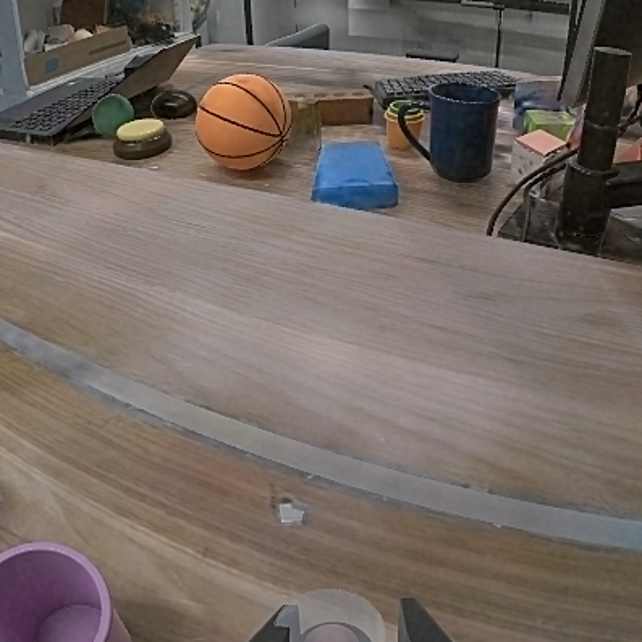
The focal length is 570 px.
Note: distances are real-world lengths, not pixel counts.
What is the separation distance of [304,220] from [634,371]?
0.300 m

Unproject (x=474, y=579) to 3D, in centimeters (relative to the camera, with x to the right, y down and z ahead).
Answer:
(6.8, 12.2, 24.0)

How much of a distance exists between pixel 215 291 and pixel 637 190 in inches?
14.47

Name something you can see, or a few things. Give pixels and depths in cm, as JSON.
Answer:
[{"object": "purple stacking cup", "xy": [12, 602], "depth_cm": 20.1}, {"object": "dark blue mug", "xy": [466, 122], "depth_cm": 58.2}, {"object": "orange toy basketball", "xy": [249, 120], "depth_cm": 60.6}]

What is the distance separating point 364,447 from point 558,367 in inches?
5.37

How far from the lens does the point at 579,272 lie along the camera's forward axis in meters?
0.419

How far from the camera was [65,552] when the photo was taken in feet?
0.663

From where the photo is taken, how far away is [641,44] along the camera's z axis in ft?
1.729

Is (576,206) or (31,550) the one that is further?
(576,206)

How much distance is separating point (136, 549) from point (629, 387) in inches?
11.68

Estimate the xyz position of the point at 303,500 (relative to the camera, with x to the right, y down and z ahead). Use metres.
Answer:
(-0.010, 0.091, 0.281)

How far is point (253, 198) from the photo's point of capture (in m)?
0.533

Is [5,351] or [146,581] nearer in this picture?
[146,581]

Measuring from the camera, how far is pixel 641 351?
1.131 ft

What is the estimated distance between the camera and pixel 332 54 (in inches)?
45.95

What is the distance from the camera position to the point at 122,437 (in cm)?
31.3

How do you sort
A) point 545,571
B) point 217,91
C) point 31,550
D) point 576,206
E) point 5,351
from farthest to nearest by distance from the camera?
point 217,91 > point 576,206 > point 5,351 > point 545,571 > point 31,550

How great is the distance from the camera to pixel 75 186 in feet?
1.870
